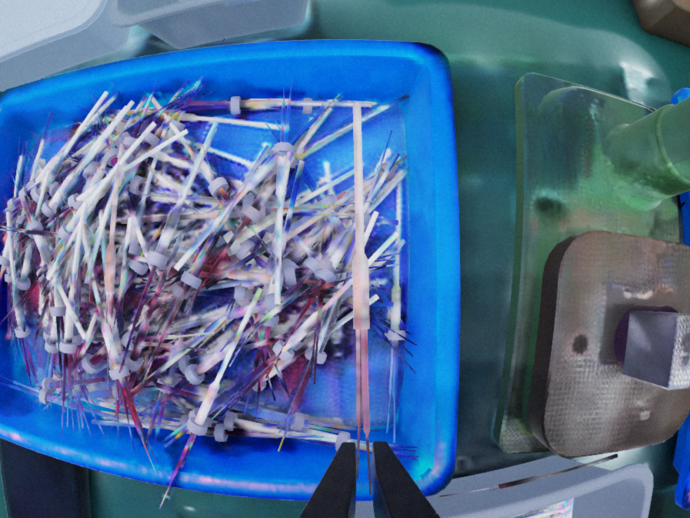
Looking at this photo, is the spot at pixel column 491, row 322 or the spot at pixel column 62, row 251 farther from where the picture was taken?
spot at pixel column 491, row 322
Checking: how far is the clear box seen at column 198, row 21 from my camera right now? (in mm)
180
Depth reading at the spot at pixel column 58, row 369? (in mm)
194
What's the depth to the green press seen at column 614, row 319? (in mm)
157
